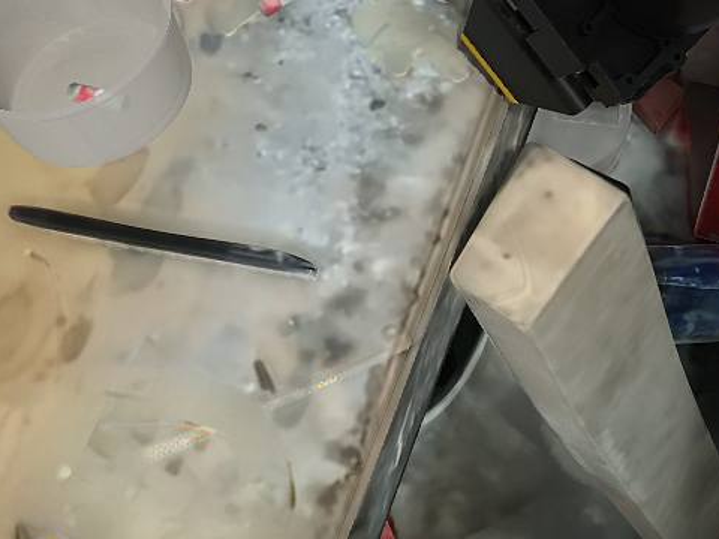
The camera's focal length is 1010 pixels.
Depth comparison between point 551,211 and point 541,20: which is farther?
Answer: Point 551,211.
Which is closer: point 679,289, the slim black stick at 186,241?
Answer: The slim black stick at 186,241.
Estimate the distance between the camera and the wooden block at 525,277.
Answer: 39.1 cm.
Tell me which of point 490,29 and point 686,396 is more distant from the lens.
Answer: Point 686,396.
